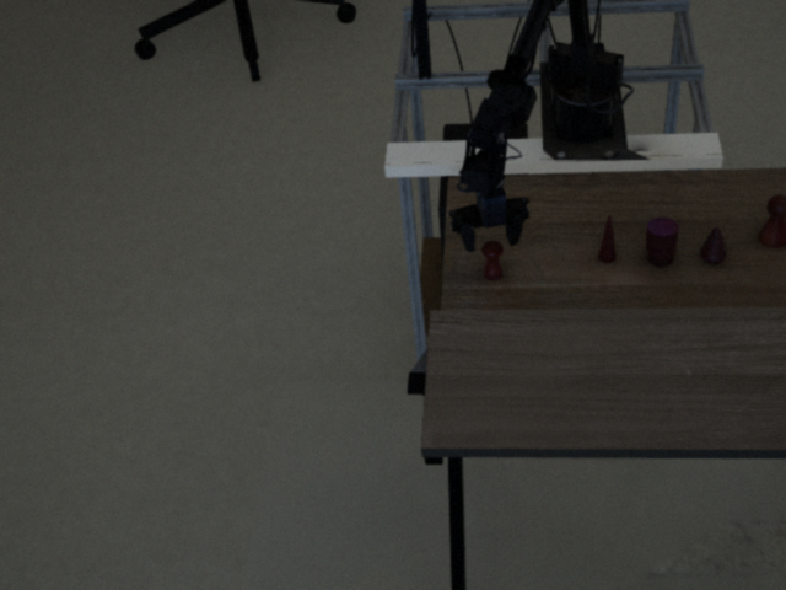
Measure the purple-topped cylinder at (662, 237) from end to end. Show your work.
Actual size ≈ 5.2 cm
Edges: (662, 217), (662, 257)
Apparent size = 257 − 217 = 40 px
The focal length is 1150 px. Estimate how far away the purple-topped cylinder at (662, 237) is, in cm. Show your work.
Depth = focal length × actual size / apparent size = 1150 × 5.2 / 40 = 149.5 cm
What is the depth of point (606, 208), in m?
1.625
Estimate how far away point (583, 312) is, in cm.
131.1
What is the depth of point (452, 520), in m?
1.636
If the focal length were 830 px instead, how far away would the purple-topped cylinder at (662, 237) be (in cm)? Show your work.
Depth = focal length × actual size / apparent size = 830 × 5.2 / 40 = 107.9 cm
